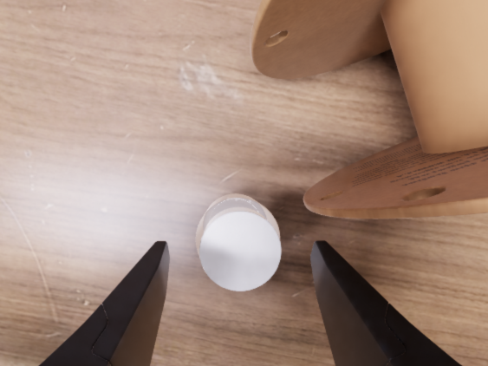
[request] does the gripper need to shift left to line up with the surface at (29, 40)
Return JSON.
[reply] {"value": true}
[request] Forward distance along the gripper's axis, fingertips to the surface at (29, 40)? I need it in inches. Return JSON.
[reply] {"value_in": 5.6}
